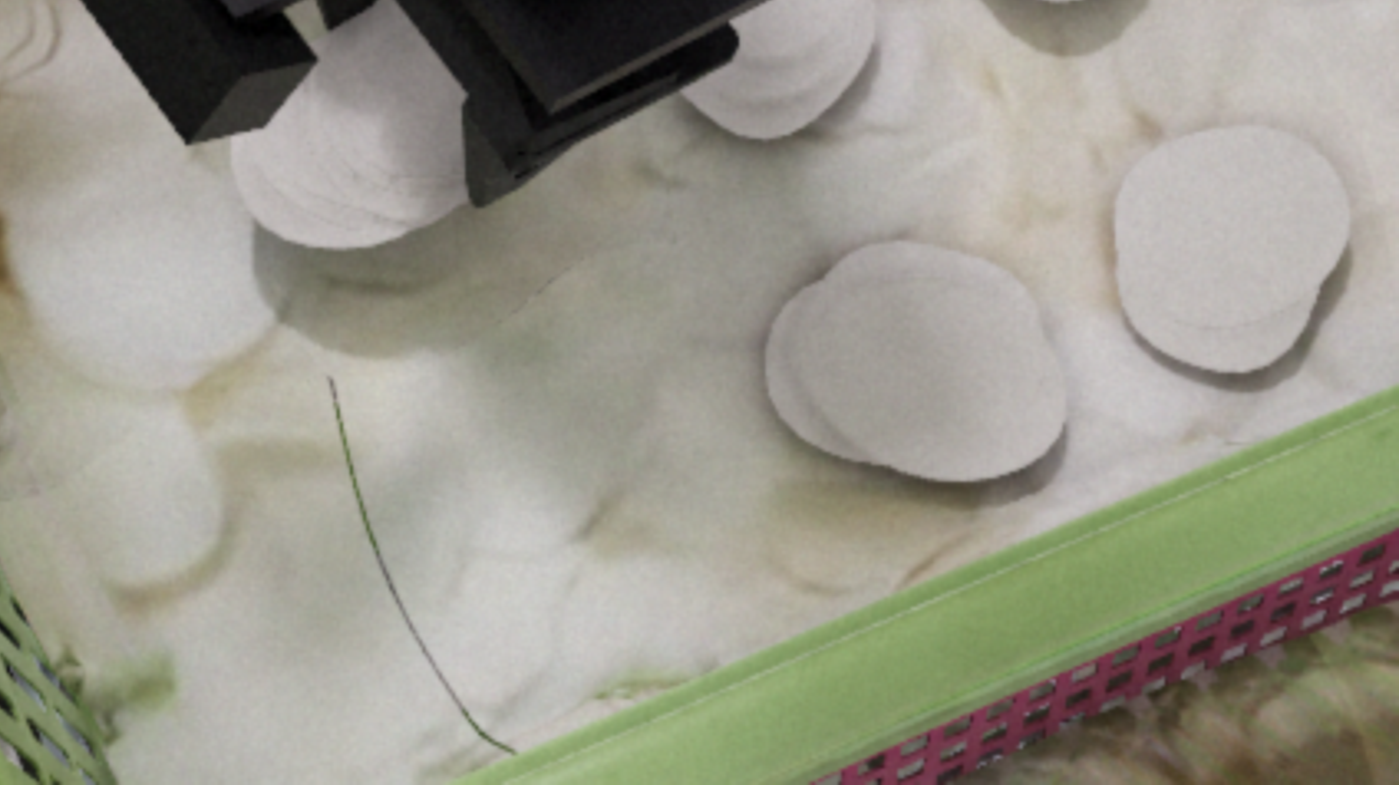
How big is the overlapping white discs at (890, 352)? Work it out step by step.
Physical size: about 7.5 cm
Endpoints: (772, 324), (1065, 394)
Size in pixels = sqrt((1065 - 772)^2 + (394 - 324)^2) = 301 px
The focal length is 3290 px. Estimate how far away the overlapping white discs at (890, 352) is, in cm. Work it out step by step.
Distance from the camera = focal length * physical size / size in pixels = 3290 * 7.5 / 301 = 82.0 cm
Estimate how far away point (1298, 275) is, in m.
0.84
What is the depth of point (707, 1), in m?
0.71
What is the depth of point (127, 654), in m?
0.80
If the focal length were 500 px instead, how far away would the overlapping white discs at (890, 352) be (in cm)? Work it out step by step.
Distance from the camera = focal length * physical size / size in pixels = 500 * 7.5 / 301 = 12.5 cm
